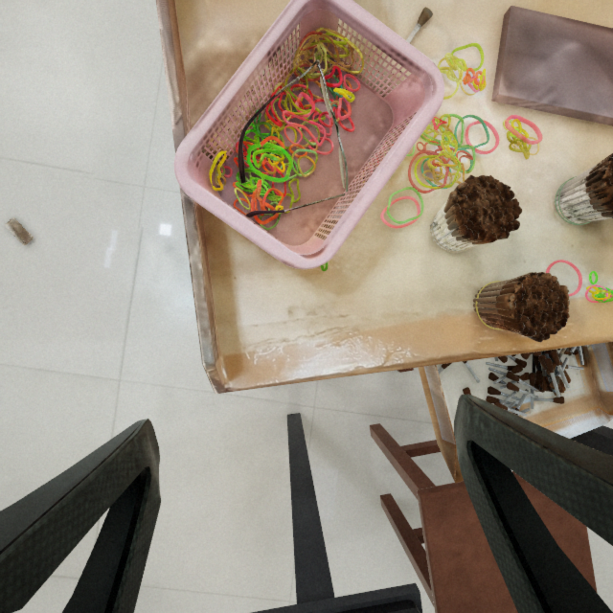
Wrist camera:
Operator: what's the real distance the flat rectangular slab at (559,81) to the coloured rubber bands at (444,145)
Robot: 14.5 centimeters
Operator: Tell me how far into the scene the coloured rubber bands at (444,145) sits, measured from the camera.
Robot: 37.1 centimeters
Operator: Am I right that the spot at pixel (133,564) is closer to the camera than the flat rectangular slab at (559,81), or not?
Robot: Yes
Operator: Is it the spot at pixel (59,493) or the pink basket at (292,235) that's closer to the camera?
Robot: The spot at pixel (59,493)
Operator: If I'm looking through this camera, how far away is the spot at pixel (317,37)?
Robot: 34.6 centimeters
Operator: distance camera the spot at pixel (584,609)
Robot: 6.9 centimeters
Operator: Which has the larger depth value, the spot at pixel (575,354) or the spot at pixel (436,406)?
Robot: The spot at pixel (575,354)
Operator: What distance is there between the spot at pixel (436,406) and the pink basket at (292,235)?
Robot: 31.8 centimeters
